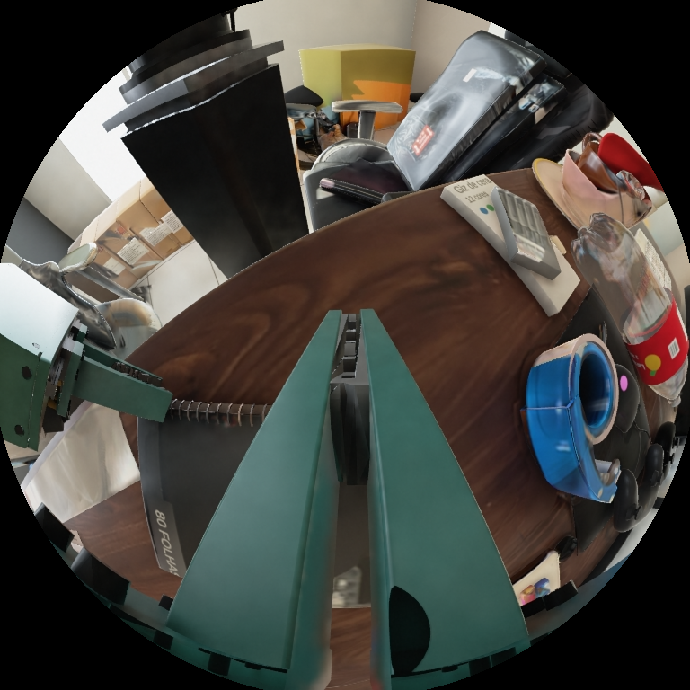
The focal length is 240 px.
Operator: If I'm looking through this camera, how far away is the point at <87, 283>?
Robot: 87.3 cm
Operator: Distance of the white crayon box at <549, 292> from the lens?
Robot: 17.4 cm
Operator: Could you check if the clear plastic bottle at <600, 255> is closer to the camera than 10 cm? Return a boolean.
Robot: false
Operator: From this vantage point, how far off is the plastic-wrapped panel at <444, 138>?
Robot: 49.3 cm
Operator: what depth is the cream plate at <550, 178> at
Robot: 25.0 cm
